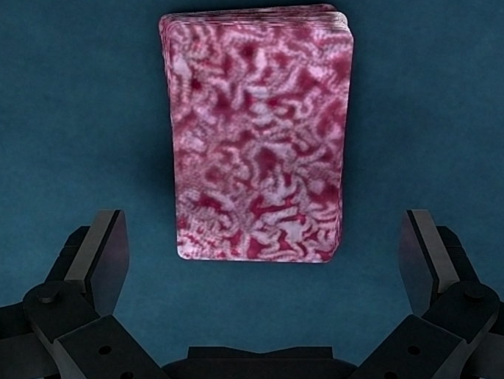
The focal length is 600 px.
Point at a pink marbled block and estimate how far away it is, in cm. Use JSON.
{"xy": [231, 144], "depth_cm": 20.2}
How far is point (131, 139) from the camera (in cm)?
21.9
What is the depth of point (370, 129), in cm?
21.8
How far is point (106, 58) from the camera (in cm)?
20.6
